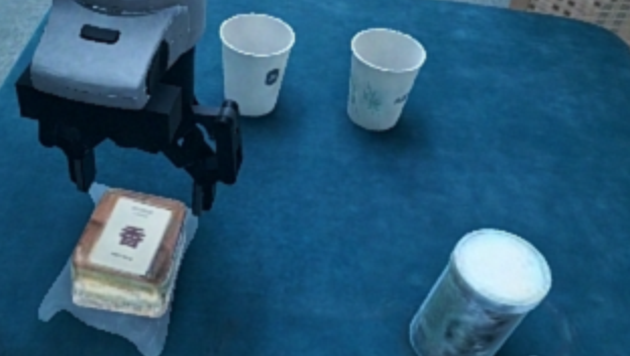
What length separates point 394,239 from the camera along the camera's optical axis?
25.97 inches

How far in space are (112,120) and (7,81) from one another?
0.377m

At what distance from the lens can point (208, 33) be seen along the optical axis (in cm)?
85.0

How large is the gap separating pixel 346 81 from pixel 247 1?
0.188 metres

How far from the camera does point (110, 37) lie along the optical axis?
0.403 metres

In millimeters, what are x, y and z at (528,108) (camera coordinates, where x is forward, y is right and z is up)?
(829, 231, 76)

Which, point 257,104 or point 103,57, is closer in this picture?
point 103,57

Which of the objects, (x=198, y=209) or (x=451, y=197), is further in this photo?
(x=451, y=197)

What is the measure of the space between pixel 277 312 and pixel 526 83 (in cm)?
43.9

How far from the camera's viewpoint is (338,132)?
2.474 feet

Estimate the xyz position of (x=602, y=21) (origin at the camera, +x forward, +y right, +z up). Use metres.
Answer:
(1.232, 0.464, 0.254)

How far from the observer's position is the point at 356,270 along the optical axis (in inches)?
24.75

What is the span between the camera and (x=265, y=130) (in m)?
0.741

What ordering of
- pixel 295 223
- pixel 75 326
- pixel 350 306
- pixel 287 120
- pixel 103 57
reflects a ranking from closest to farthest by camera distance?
pixel 103 57 < pixel 75 326 < pixel 350 306 < pixel 295 223 < pixel 287 120

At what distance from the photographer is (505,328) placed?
0.532 meters

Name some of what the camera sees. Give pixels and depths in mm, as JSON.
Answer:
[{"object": "white canister", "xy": [441, 330], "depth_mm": 550}, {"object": "packaged food", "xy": [120, 282], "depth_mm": 554}, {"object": "white paper cup", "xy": [265, 59], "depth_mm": 696}]

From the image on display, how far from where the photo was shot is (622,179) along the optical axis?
2.506 feet
